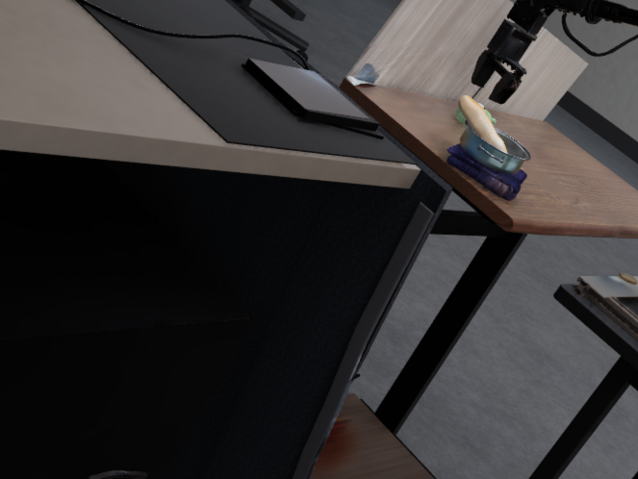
Query: Quick one: the point at <295, 356> or the flat square slab near <325, 102>, which is farther out from the camera?
Result: point at <295, 356>
Query: Quick one: the point at <414, 150> or the point at <58, 122>, which is farther out from the camera?
Result: point at <414, 150>
Query: Quick one: the purple folded towel near <502, 184> or the point at <605, 175>, which is farther out from the camera?
Result: point at <605, 175>
